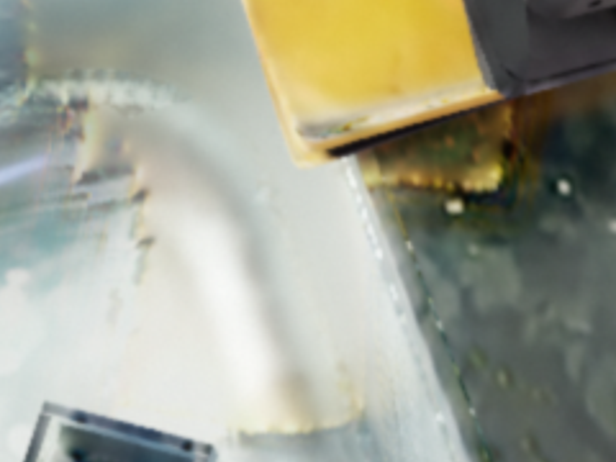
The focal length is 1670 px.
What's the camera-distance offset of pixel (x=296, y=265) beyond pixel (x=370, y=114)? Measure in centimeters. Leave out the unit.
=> 14.8
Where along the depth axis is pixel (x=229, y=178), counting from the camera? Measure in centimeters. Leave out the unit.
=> 50.6
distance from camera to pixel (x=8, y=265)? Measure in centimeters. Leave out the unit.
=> 51.4
